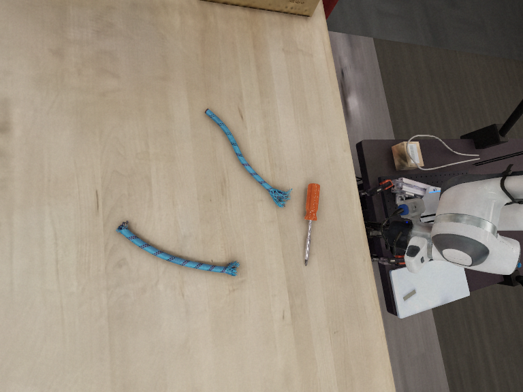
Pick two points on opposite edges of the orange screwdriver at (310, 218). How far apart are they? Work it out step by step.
Actual size ≈ 18.9 cm
Endpoints: (306, 266), (314, 183)
Apparent size = √((314 - 306)² + (266 - 183)²) = 83 px
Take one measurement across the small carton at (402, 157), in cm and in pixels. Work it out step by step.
Actual size ≈ 9.9 cm
Endpoints: (396, 144), (407, 169)
Apparent size = √((407 - 396)² + (169 - 144)²) = 27 px
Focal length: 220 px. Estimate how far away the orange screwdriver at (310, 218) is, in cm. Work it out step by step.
Distance from the camera = focal length · actual size / apparent size = 220 · 18.9 / 83 = 50.1 cm
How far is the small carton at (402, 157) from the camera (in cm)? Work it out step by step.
Distance from the camera = focal length · actual size / apparent size = 220 · 9.9 / 27 = 80.7 cm
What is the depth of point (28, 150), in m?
0.391
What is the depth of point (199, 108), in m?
0.493
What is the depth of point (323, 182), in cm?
55.4
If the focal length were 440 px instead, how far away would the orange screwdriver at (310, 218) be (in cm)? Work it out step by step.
Distance from the camera = focal length · actual size / apparent size = 440 · 18.9 / 83 = 100.2 cm
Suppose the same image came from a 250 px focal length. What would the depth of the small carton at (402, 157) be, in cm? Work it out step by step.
Distance from the camera = focal length · actual size / apparent size = 250 · 9.9 / 27 = 91.7 cm
